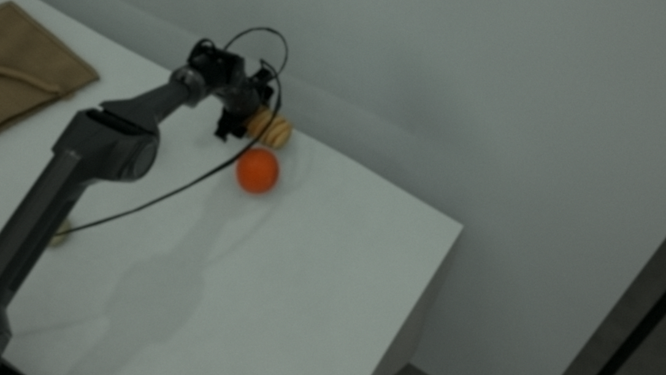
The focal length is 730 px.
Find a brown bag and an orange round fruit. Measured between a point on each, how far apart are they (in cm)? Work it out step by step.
Brown bag: pixel (14, 74), depth ~ 133.4 cm
Orange round fruit: pixel (252, 174), depth ~ 120.1 cm
Offset across the image ~ 47.8 cm
Depth offset = 133.4 - 120.1 = 13.3 cm
Total distance = sqrt(offset across the image**2 + depth offset**2) = sqrt(47.8**2 + 13.3**2) = 49.6 cm
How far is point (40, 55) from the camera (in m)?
1.399
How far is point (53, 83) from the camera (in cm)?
135.1
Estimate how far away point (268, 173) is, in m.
1.206
